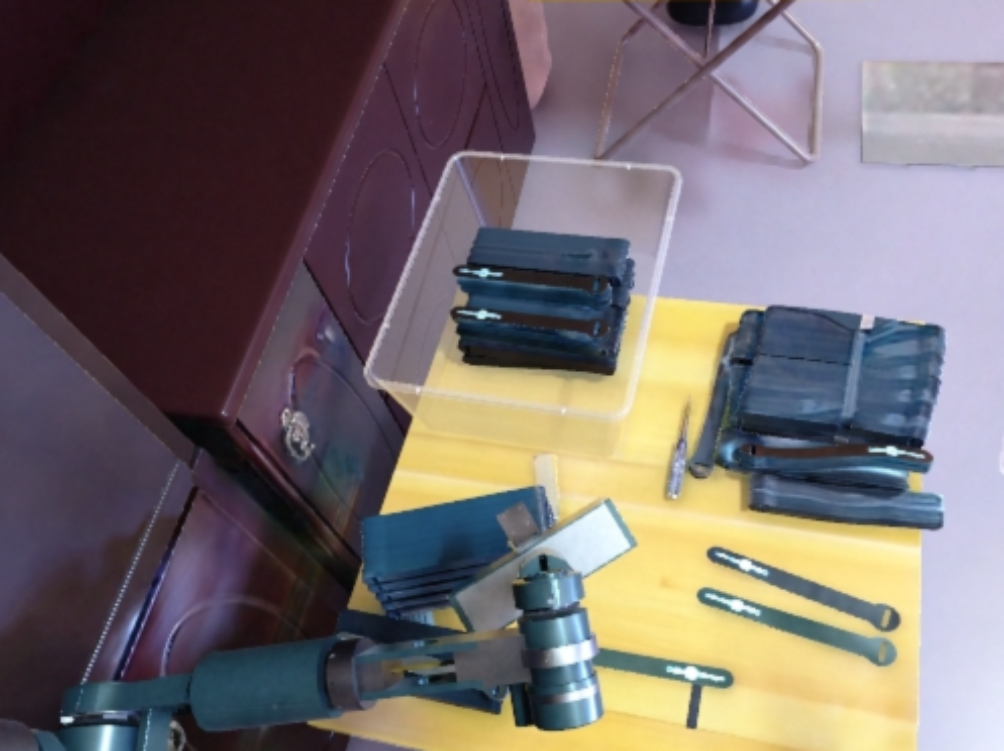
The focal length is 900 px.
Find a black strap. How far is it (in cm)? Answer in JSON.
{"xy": [857, 610], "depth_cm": 92.0}
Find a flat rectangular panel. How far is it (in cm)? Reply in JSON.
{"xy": [972, 114], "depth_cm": 193.1}
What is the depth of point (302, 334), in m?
1.057
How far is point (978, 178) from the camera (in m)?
1.843
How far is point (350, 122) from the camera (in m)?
1.107
